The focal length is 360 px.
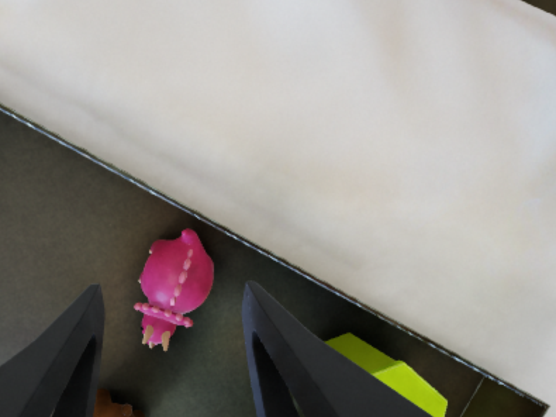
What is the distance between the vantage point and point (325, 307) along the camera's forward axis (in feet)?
0.671

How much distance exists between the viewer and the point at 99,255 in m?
0.160

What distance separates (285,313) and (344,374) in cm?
2.4

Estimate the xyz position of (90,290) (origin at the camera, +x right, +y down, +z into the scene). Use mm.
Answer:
(-54, 24, 89)

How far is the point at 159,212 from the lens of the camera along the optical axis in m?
0.171

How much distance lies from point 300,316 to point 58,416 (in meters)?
0.140

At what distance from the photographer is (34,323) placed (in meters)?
0.149

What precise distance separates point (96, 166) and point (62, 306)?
0.239 ft

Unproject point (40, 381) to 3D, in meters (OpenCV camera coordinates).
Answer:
(-0.042, 0.031, 0.051)

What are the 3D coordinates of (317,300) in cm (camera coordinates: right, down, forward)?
(1.6, 5.2, 20.3)

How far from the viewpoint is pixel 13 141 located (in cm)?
14.5

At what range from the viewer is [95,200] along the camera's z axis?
0.159 m

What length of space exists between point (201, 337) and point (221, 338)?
0.011m

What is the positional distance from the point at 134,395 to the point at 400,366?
5.04 inches

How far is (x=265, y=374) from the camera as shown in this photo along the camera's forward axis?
97 millimetres

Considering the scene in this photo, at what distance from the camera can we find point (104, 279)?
16.1 cm

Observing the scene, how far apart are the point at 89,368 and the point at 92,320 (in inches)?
0.53

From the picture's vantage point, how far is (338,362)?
0.235ft
